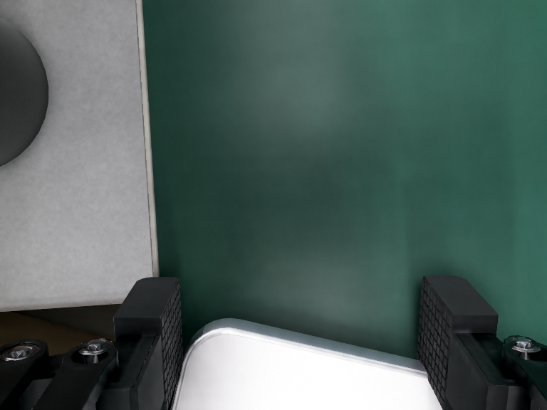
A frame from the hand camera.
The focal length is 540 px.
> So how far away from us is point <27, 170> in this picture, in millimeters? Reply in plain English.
The distance from the camera to point <27, 170> comes out to 579 millimeters.
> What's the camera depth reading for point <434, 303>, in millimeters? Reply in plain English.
From the lens, point <434, 303> is about 98 millimeters away.
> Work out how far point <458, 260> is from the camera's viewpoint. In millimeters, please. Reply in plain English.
From the viewpoint of this photo, point <458, 260> is 109 millimeters away.
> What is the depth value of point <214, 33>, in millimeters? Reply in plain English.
The distance between the lens and point <214, 33> is 107 millimeters.
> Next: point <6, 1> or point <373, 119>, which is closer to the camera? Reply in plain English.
Of point <6, 1> and point <373, 119>, the one in front from the camera's view is point <373, 119>.
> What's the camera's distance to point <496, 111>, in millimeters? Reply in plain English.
Along the camera's viewing axis, point <496, 111> is 108 millimeters out.
